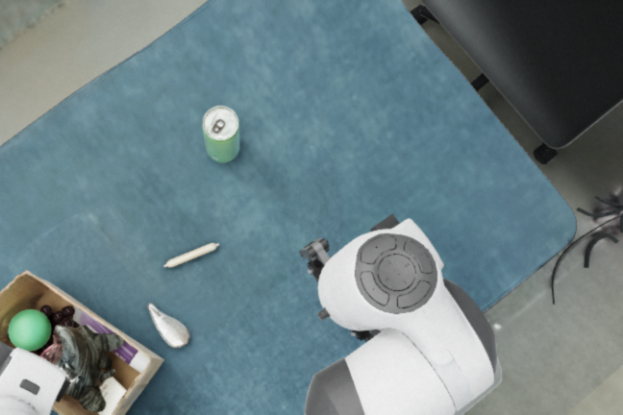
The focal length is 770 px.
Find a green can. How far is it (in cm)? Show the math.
Position in the image: (228, 146)
Edge pixels: (203, 134), (239, 134)
Apparent size = 239 − 203 = 36 px
Real size ≈ 5.5 cm
Depth = focal length × real size ÷ apparent size = 770 × 5.5 ÷ 36 = 117.6 cm
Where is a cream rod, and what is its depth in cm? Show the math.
Position in the image: (205, 250)
Edge pixels: (163, 266), (219, 244)
Apparent size = √((219 − 163)² + (266 − 244)²) = 60 px
Real size ≈ 9.9 cm
Depth = focal length × real size ÷ apparent size = 770 × 9.9 ÷ 60 = 127.0 cm
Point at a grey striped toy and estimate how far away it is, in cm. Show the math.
Position in the image: (84, 349)
Edge pixels: (41, 354), (113, 375)
Apparent size = √((113 − 41)² + (375 − 354)²) = 75 px
Real size ≈ 11.5 cm
Depth = focal length × real size ÷ apparent size = 770 × 11.5 ÷ 75 = 118.1 cm
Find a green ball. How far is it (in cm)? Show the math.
Position in the image: (32, 326)
Edge pixels: (8, 329), (50, 329)
Apparent size = 50 − 8 = 42 px
Real size ≈ 6.1 cm
Depth = focal length × real size ÷ apparent size = 770 × 6.1 ÷ 42 = 111.8 cm
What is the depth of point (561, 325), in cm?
203.4
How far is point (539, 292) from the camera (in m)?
2.048
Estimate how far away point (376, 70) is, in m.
1.357
